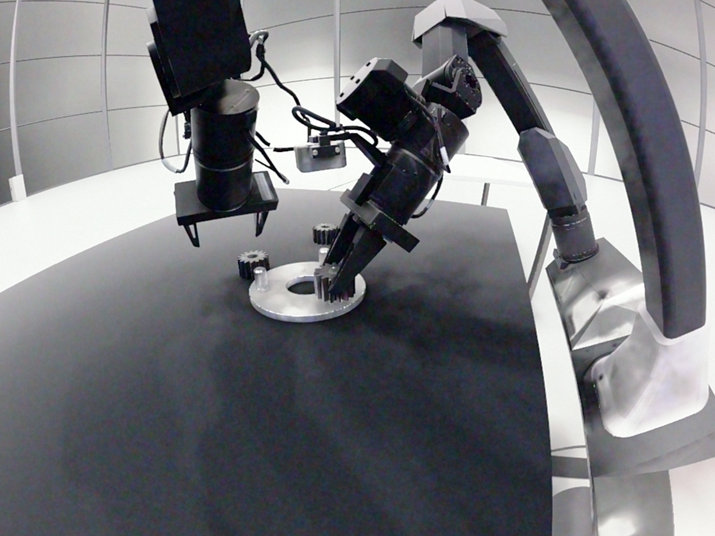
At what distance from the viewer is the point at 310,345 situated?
291mm

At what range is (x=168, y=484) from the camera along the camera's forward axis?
0.149 m

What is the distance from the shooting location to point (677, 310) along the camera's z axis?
181 mm

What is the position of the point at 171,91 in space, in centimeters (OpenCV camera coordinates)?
(-11.9, -11.4, 16.8)

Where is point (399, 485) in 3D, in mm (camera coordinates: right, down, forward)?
(25, 128, 164)

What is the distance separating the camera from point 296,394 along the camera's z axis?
0.769 feet

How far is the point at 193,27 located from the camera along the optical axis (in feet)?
0.450

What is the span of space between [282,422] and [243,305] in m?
0.176

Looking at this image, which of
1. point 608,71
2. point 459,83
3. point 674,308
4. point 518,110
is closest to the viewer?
point 608,71

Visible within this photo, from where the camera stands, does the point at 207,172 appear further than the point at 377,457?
Yes

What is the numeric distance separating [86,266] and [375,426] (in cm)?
56.1

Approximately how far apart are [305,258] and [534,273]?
4.614 feet

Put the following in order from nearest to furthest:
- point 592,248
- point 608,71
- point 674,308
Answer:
1. point 608,71
2. point 674,308
3. point 592,248

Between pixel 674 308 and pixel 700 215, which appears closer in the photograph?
pixel 700 215

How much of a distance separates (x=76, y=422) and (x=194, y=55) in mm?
282

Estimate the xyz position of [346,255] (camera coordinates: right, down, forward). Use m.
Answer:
(-0.010, -0.012, 0.304)

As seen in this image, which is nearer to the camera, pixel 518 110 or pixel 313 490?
pixel 313 490

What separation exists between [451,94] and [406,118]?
69mm

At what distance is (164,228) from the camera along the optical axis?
2.090 ft

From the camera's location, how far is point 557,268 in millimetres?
543

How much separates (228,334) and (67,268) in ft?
1.439

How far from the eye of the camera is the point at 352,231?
0.344 m

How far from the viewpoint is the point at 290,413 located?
21.7 cm
